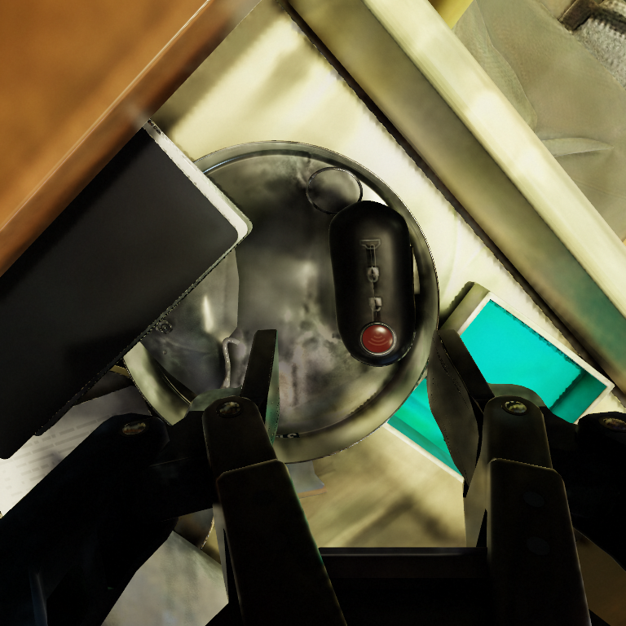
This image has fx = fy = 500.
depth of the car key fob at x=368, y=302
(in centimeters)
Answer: I'd say 19.4 centimeters.
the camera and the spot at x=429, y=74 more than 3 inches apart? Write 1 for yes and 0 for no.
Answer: 1
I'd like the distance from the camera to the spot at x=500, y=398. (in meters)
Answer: The spot at x=500, y=398 sits about 0.110 meters away.
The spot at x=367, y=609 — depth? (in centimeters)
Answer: Close to 6.9 centimeters.
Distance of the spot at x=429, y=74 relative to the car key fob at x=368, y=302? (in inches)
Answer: roughly 3.4 inches
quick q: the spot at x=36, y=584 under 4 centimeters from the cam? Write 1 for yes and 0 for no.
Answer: 0
